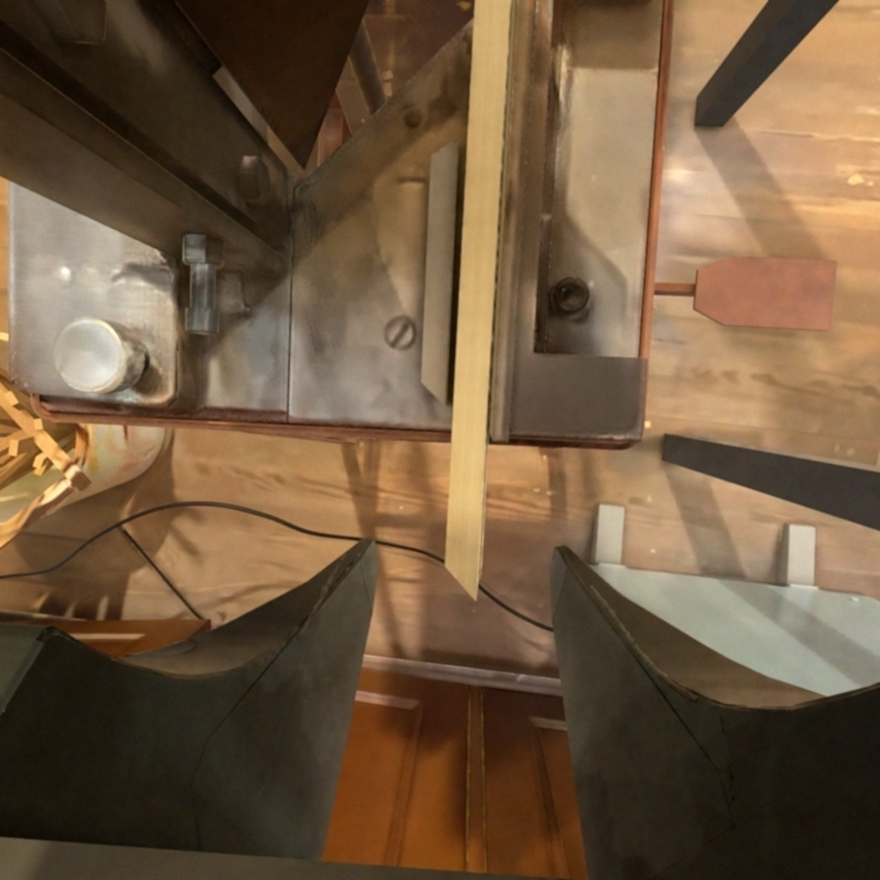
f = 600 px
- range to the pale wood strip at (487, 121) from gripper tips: 12.3cm
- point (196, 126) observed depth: 15.3cm
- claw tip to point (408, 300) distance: 11.3cm
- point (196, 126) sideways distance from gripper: Left: 7.3cm
